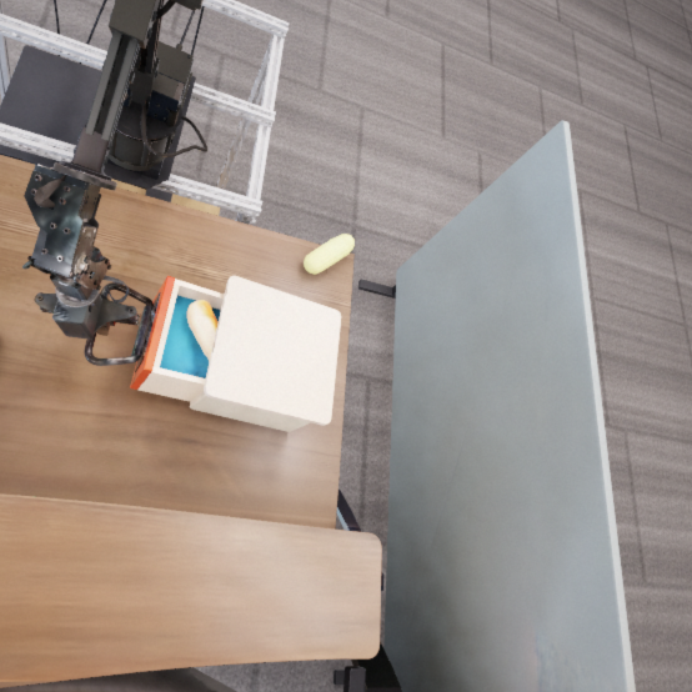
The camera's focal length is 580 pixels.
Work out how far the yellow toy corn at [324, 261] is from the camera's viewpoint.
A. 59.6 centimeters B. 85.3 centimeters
B.
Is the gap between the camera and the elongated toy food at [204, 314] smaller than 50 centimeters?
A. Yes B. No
B.
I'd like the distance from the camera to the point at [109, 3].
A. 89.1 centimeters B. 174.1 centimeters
B.
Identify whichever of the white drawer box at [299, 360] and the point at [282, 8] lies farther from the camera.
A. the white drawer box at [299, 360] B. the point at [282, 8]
B.
